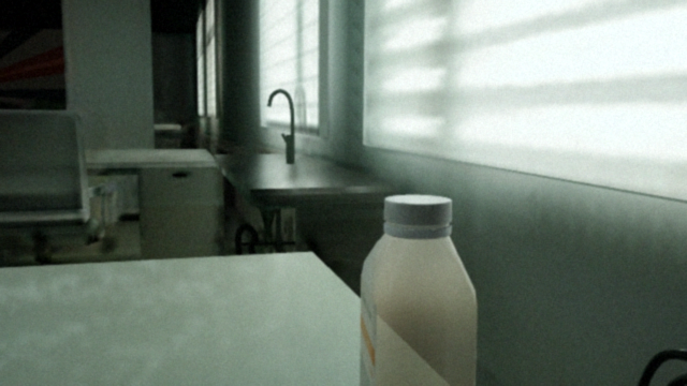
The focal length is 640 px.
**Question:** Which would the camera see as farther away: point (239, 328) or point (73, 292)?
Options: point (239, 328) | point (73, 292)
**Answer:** point (73, 292)

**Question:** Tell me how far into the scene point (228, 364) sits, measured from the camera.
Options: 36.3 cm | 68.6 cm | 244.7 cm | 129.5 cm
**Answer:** 68.6 cm

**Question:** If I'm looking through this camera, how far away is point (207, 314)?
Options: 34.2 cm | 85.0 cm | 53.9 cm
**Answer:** 85.0 cm

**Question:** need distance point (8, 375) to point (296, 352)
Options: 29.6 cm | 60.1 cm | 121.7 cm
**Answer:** 29.6 cm

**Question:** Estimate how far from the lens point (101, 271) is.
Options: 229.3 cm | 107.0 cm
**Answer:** 107.0 cm

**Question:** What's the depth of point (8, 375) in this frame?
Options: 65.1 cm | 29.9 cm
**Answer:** 65.1 cm

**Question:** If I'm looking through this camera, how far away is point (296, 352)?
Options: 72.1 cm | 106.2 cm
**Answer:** 72.1 cm

